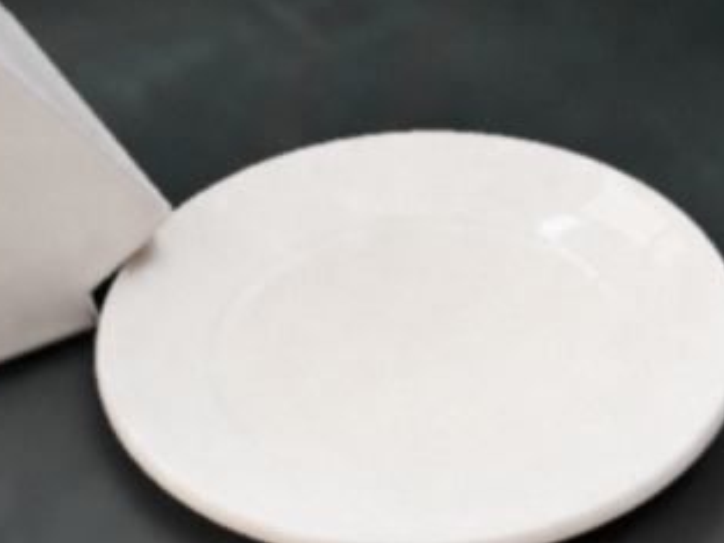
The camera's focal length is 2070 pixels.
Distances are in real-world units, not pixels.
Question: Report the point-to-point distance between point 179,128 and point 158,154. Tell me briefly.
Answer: ~0.9 cm

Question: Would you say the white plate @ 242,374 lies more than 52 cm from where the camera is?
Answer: Nope.

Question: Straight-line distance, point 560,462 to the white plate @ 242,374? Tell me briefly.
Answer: About 5.3 cm apart.

